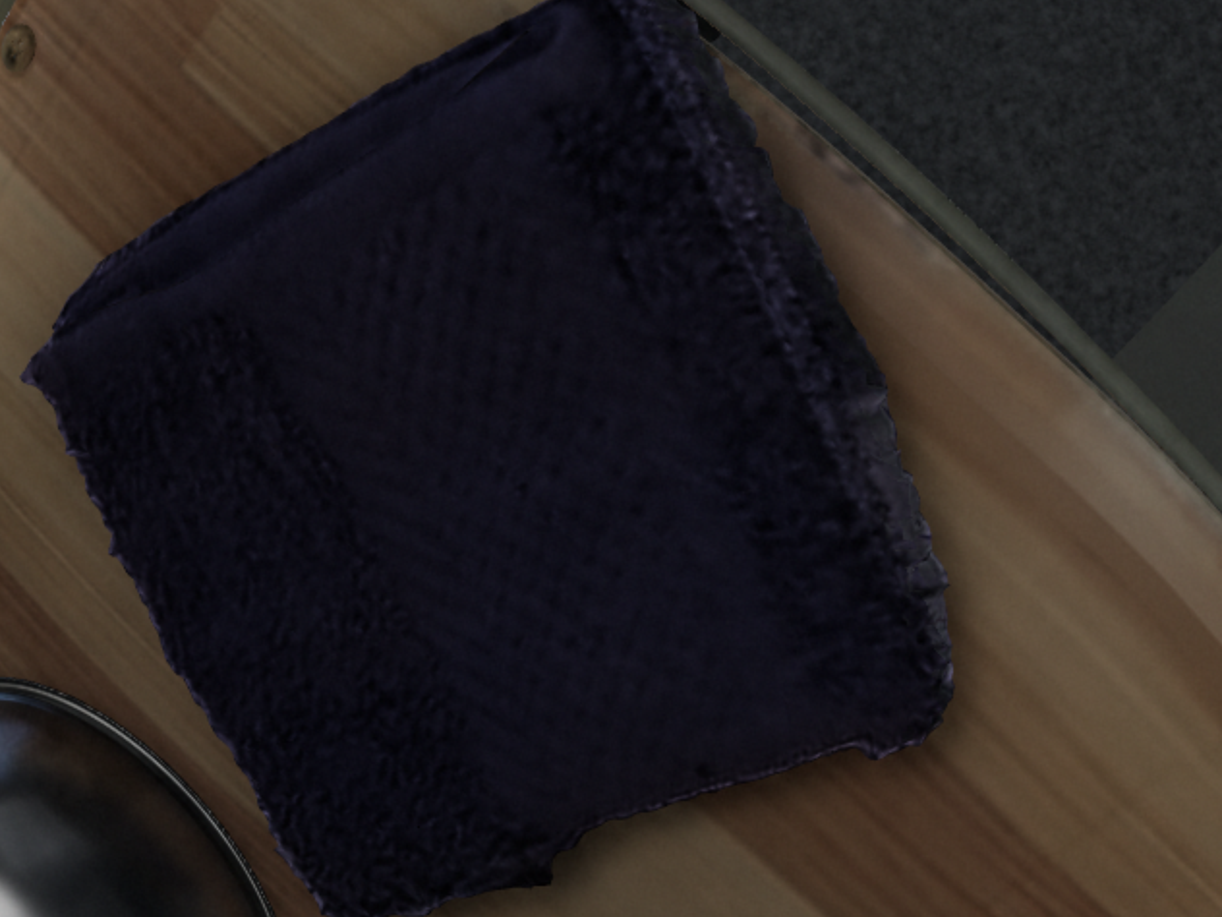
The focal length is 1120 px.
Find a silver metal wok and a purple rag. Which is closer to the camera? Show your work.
Silver metal wok: at (18, 780), depth: about 16.3 cm
Purple rag: at (660, 513), depth: about 13.6 cm
Compare the depths: 13.6 < 16.3
Closer: purple rag
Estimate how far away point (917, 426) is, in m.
0.136
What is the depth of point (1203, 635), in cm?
13.6
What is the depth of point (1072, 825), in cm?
14.7
